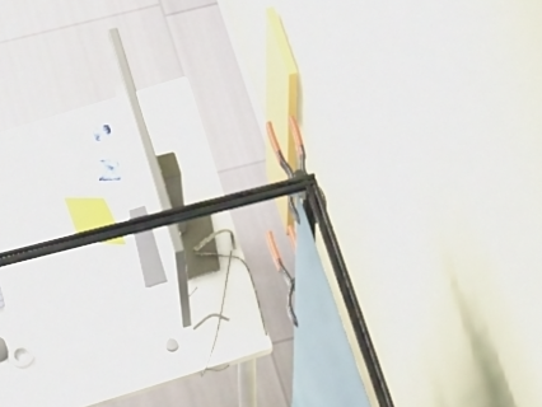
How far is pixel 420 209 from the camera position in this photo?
157.56 inches

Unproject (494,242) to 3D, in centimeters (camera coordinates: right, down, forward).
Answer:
(35.1, 6.1, 350.0)

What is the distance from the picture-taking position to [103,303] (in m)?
4.67

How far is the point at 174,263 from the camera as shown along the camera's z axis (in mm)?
4340

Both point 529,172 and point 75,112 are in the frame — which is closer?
point 529,172

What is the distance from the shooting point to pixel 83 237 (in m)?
3.58

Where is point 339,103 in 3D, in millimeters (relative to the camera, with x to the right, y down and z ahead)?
(139, -204, 4546)

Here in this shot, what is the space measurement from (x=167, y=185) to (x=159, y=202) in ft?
0.68

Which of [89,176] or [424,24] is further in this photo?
[89,176]

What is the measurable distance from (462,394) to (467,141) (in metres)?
0.70

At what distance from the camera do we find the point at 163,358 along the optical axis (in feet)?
15.13

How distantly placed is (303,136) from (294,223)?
456 mm

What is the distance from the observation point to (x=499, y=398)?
375.1 centimetres

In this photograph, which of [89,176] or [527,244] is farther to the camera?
[89,176]

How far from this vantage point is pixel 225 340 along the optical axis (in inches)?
182.35

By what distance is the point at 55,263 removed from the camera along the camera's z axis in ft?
15.48

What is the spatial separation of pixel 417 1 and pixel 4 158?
1.50 meters
